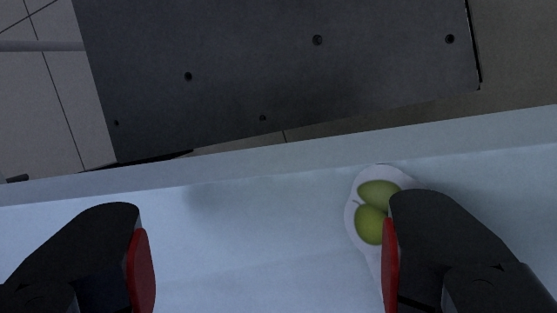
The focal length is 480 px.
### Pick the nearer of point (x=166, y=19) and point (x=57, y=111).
point (x=166, y=19)

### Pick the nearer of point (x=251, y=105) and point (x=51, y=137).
point (x=251, y=105)

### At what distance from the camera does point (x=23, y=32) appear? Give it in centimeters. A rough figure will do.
129 cm

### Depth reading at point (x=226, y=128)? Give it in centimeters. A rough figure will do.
64 cm

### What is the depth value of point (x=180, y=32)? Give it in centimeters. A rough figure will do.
63 cm

